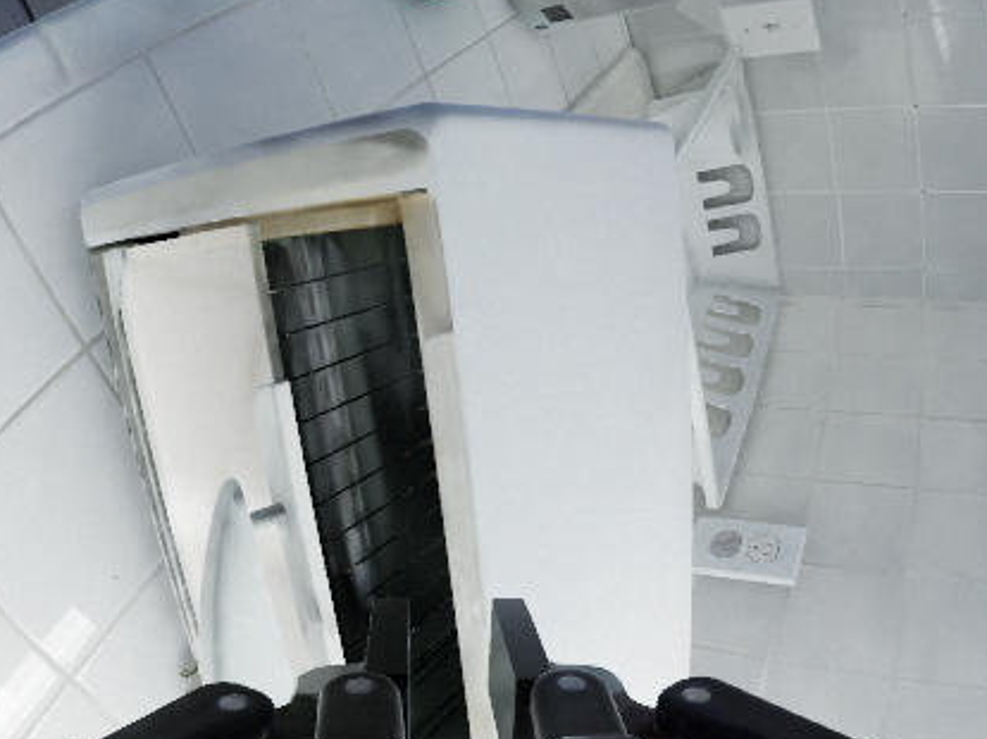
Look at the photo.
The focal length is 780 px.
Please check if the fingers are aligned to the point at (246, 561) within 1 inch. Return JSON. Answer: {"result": false}
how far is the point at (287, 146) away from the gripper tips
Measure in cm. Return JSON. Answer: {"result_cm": 15.1}
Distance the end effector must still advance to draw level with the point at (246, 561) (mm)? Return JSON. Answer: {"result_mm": 30}
